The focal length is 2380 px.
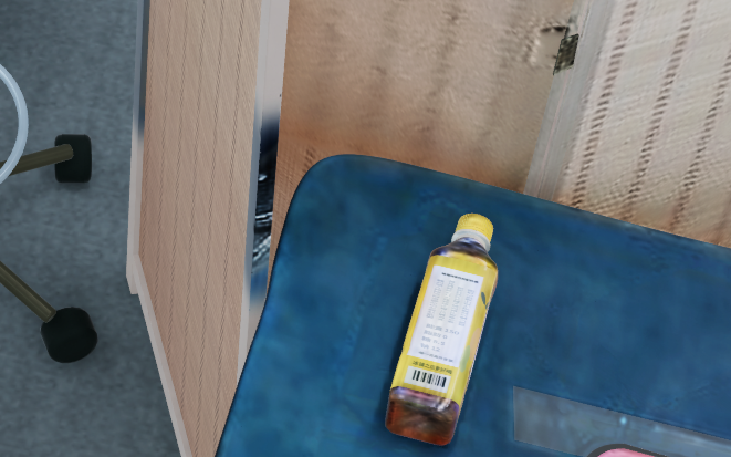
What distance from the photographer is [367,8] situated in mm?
2241

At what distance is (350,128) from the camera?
2.38m

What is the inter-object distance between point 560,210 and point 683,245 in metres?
0.11

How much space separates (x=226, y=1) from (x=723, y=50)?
0.46m

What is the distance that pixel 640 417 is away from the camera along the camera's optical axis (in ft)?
6.48

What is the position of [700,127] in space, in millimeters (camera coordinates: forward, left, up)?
(2251, -316, 95)

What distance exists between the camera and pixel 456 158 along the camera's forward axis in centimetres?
226.2

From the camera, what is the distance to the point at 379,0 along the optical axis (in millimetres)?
2220

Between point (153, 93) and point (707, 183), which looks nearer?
point (707, 183)

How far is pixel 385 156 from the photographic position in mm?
2355

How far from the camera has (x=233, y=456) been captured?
1.91m

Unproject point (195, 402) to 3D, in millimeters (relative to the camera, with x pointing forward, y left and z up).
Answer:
(2594, 185, -189)

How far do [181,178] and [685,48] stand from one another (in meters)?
0.58

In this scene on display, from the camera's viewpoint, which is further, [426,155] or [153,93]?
[153,93]

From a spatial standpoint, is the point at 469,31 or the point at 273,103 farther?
the point at 469,31

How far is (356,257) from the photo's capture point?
2046 millimetres

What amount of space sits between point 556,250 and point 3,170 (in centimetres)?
84.0
